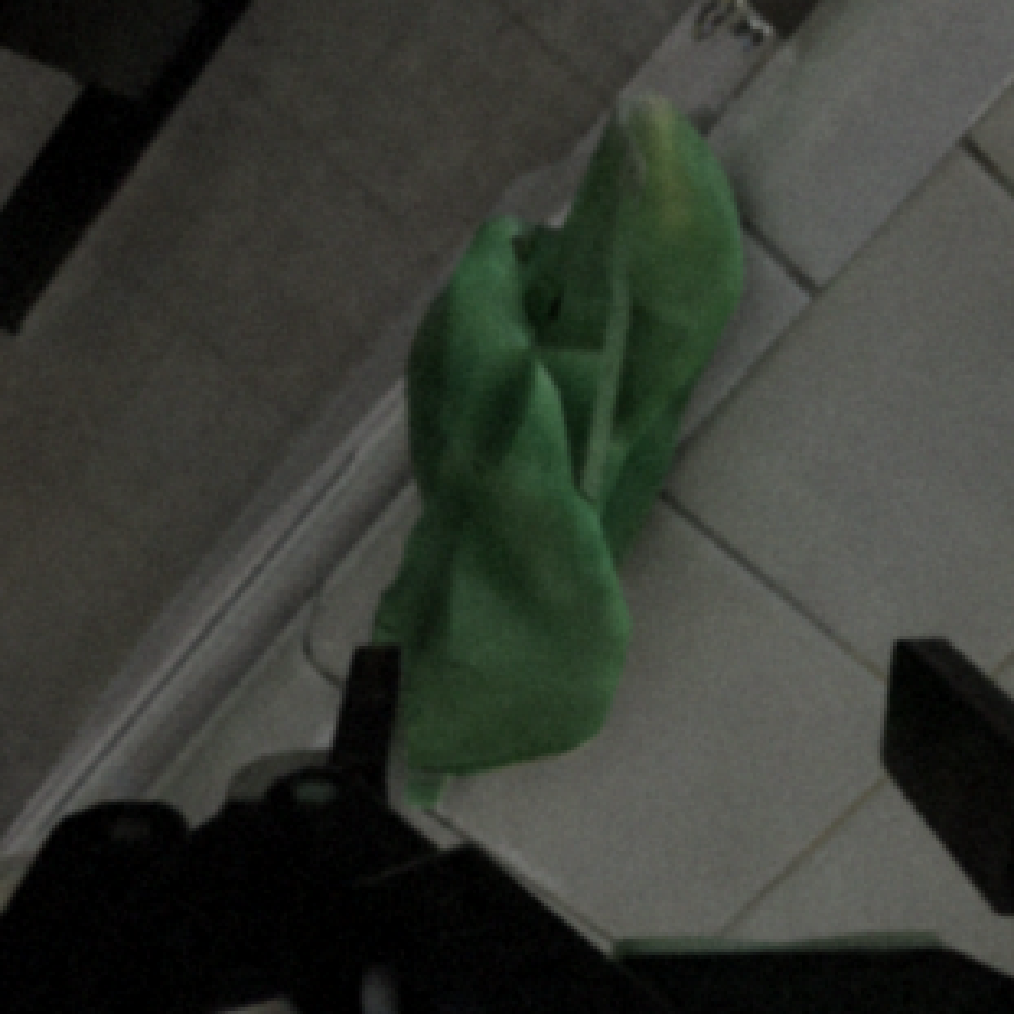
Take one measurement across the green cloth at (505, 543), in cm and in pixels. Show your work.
Actual span ≈ 16.4 cm
Endpoints: (422, 808), (648, 91)
Span in pixels = √((648 − 422)² + (808 − 91)²) = 752 px
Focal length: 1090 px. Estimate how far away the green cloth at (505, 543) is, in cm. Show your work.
Distance from the camera = focal length × actual span / span in pixels = 1090 × 16.4 / 752 = 23.8 cm
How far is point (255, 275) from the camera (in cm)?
115.1
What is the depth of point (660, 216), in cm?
23.1
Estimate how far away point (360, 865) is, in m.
0.103
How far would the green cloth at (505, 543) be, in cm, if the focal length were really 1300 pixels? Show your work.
Distance from the camera = focal length × actual span / span in pixels = 1300 × 16.4 / 752 = 28.4 cm
